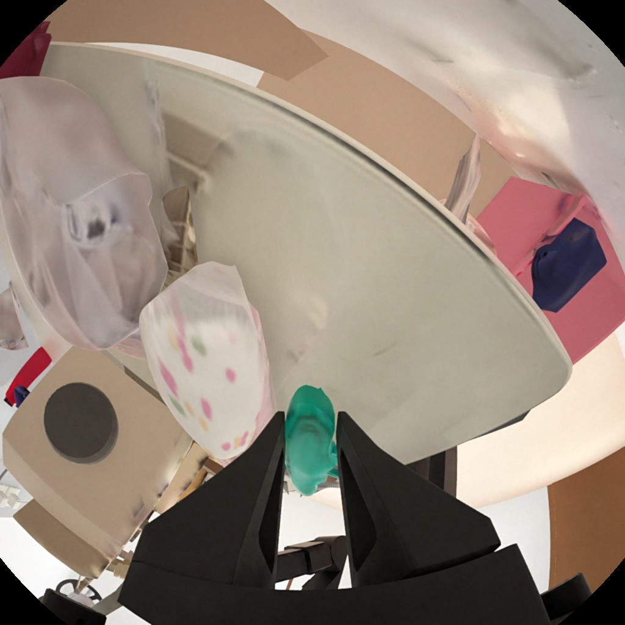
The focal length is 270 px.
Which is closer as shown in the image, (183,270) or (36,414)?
(183,270)

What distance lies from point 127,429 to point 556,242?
0.589 meters

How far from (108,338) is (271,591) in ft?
0.366

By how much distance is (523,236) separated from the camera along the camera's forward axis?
0.393m

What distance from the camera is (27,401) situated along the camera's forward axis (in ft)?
0.415

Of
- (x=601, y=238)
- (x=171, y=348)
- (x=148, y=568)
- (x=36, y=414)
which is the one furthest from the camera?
(x=601, y=238)

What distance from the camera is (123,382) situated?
0.193 meters

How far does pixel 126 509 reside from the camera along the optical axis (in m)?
0.132

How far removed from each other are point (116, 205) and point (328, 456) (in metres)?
0.131

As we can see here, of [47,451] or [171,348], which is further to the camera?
[47,451]

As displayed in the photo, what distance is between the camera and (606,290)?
1.198ft

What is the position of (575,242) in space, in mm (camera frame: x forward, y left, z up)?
(269, -402, 107)

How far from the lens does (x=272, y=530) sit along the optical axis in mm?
71

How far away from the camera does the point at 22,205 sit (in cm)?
4.9

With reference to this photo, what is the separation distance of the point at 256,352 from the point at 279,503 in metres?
0.056

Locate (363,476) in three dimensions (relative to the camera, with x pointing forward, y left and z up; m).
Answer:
(0.061, -0.013, -0.042)

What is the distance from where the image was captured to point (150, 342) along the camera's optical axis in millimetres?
87
